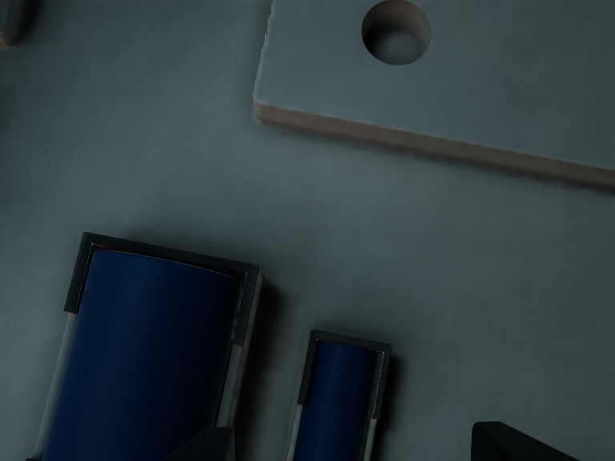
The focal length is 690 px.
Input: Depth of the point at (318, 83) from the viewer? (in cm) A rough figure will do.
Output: 16
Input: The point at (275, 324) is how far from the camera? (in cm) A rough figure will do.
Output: 17
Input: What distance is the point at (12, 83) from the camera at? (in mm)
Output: 178
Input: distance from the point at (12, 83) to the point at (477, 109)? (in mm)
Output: 117
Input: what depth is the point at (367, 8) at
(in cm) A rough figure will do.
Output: 17
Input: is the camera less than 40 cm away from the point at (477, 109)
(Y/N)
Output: Y.
